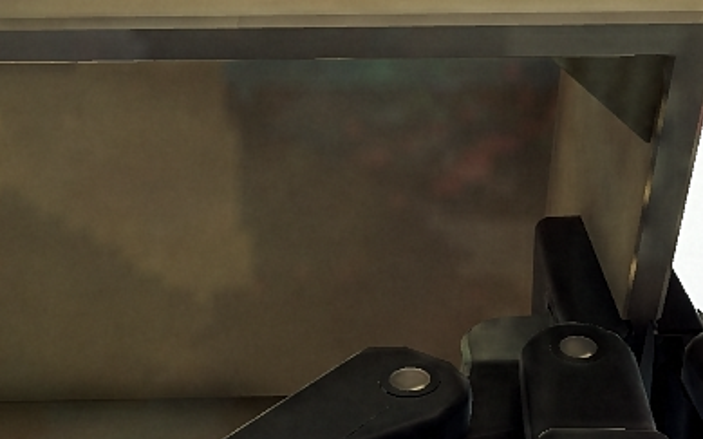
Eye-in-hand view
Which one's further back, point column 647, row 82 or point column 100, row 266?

Point column 100, row 266

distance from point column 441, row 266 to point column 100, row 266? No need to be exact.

About 6 centimeters

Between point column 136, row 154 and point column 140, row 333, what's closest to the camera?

Point column 136, row 154

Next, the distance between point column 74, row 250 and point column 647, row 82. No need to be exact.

About 12 centimeters

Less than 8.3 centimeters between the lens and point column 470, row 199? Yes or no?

No

